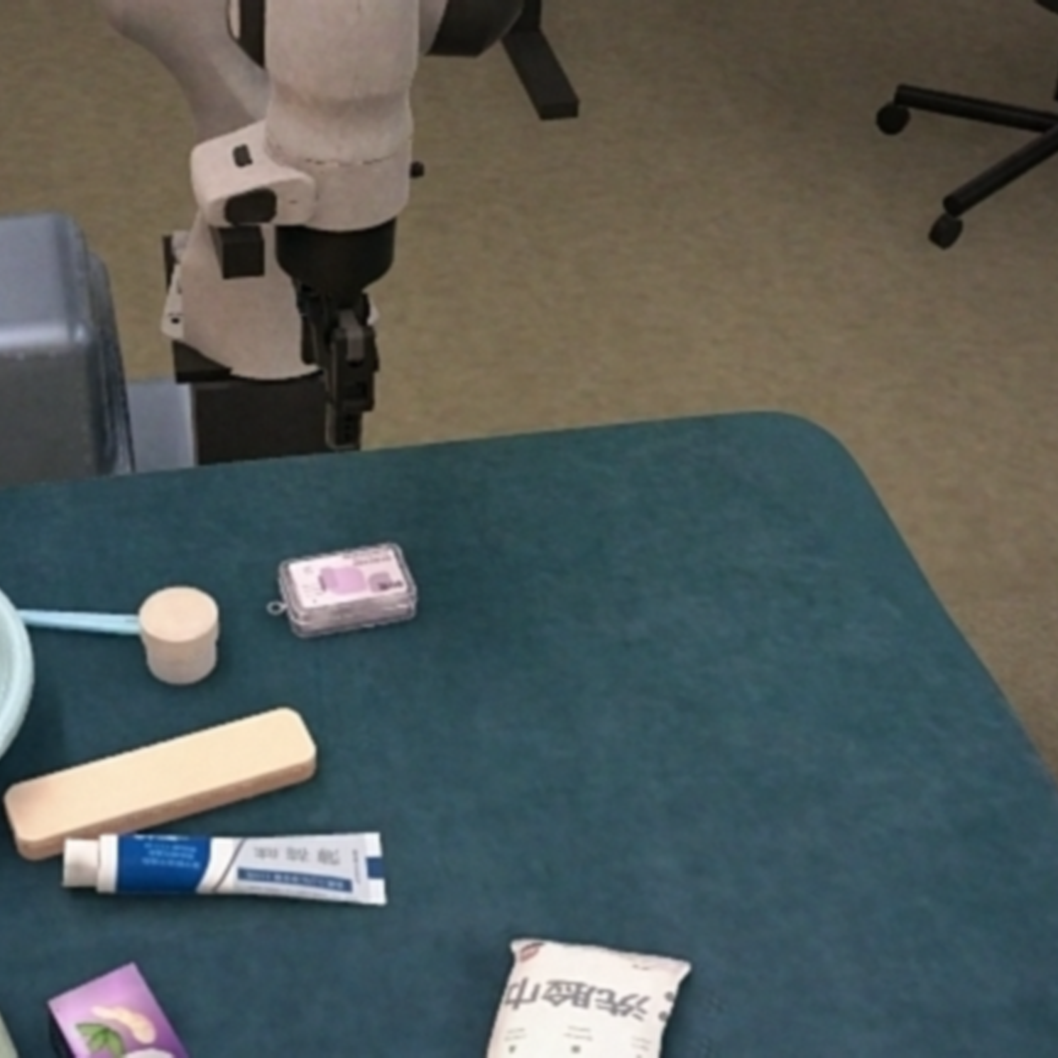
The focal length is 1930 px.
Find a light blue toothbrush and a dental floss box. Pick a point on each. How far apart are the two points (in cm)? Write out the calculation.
Light blue toothbrush: pixel (33, 618), depth ≈ 137.7 cm
Dental floss box: pixel (344, 576), depth ≈ 139.3 cm
Difference in the image plane ≈ 22.4 cm
Depth difference = 139.3 - 137.7 = 1.6 cm
Straight-line distance = √(difference in the image plane² + depth difference²) = √(22.4² + 1.6²) = 22.5 cm
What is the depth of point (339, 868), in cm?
121.8
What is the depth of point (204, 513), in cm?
147.9
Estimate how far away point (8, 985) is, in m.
1.16
